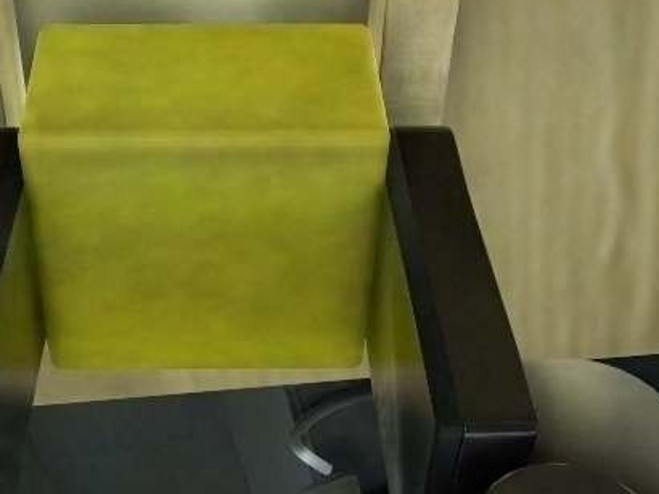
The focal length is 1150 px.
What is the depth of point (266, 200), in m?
0.099
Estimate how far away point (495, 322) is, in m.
0.086
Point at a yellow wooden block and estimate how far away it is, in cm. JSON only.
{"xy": [204, 258], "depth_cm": 10.4}
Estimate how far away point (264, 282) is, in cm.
10.6
